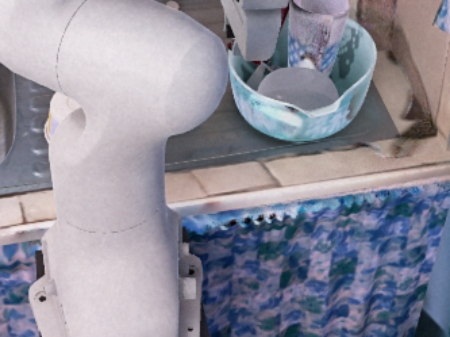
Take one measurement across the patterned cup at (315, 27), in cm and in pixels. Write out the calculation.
Physical span ≈ 7.8 cm
Edge pixels: (289, 22), (343, 34)
Span in pixels = √((343 - 289)² + (34 - 22)²) = 55 px
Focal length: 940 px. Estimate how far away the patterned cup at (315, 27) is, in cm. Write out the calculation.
Depth = focal length · physical span / span in pixels = 940 · 7.8 / 55 = 133.3 cm
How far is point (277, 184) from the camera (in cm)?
121.7
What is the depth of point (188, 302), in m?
1.027
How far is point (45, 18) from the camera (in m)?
0.805
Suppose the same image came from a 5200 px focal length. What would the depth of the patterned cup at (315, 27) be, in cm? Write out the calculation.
Depth = focal length · physical span / span in pixels = 5200 · 7.8 / 55 = 737.5 cm
